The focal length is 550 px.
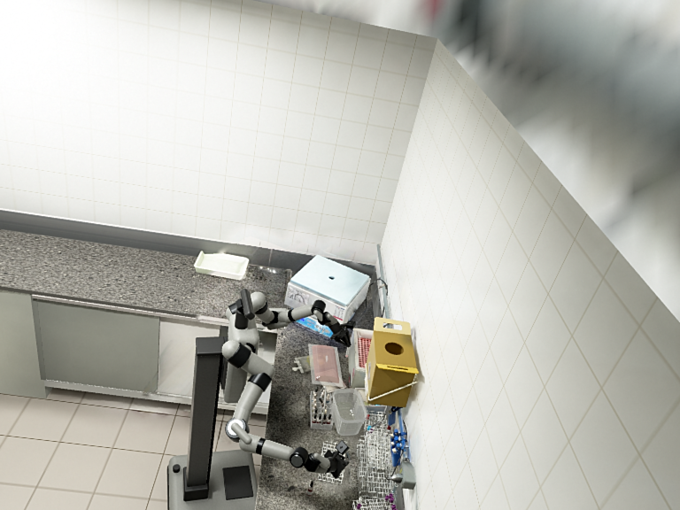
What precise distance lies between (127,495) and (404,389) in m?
1.821

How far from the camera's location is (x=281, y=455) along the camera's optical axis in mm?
2164

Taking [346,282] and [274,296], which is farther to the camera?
[274,296]

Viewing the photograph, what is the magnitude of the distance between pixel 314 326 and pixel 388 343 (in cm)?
85.9

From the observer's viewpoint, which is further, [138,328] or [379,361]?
[138,328]

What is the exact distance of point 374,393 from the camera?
7.645 ft

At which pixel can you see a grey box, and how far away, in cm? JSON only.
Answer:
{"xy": [410, 482], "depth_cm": 210.9}

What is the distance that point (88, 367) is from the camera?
3377 mm

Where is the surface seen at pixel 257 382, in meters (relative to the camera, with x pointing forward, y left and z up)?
(2.314, 0.349, -0.539)

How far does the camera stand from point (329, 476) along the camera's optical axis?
2426mm

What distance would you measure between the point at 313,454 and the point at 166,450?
1.570m

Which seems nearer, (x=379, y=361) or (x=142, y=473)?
(x=379, y=361)

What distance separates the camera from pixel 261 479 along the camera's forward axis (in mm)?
2349

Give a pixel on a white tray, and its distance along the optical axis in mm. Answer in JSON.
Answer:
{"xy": [216, 262], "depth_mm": 3616}

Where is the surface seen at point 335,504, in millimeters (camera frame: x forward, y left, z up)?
(2318, 21, -1052)

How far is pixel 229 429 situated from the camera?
2.222 metres

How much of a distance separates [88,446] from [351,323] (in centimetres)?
185.4

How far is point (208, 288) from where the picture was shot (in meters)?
3.382

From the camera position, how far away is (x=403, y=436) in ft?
7.576

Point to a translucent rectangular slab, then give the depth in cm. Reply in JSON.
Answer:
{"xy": [328, 374], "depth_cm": 288.5}
